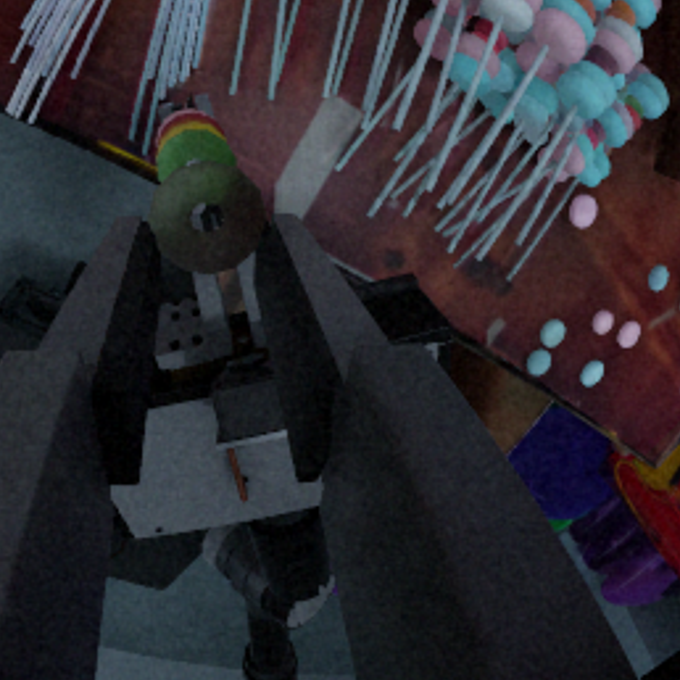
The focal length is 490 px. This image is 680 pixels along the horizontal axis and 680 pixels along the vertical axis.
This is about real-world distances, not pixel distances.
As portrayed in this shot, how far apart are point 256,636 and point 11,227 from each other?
864 mm

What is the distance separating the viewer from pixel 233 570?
0.306 m

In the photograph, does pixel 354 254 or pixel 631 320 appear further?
pixel 631 320

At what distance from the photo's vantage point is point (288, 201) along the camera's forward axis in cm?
27.1

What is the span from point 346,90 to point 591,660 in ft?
0.892

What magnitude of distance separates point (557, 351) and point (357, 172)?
9.62 inches

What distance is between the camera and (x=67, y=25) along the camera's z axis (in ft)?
0.582

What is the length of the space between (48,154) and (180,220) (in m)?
0.899

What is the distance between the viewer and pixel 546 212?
0.323 m

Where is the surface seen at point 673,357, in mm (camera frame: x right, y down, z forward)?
(379, 24, 468)

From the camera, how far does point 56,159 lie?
74.8 cm

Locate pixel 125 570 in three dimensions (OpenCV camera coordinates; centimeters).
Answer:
(-41.9, 49.3, 87.3)

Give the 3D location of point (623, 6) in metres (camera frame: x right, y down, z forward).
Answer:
(0.154, -0.155, 0.179)

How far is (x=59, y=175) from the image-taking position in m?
0.765

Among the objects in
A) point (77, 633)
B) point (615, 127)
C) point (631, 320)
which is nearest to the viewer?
point (77, 633)

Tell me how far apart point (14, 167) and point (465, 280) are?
0.840 metres

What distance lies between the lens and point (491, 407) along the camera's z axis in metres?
0.804

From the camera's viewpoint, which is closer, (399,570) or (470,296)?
(399,570)

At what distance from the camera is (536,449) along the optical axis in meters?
1.320

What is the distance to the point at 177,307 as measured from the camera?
0.603 ft

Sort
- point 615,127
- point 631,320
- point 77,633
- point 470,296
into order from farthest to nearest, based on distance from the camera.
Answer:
point 631,320, point 470,296, point 615,127, point 77,633

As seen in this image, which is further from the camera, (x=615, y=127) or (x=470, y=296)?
(x=470, y=296)

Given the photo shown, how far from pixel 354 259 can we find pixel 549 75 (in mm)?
160
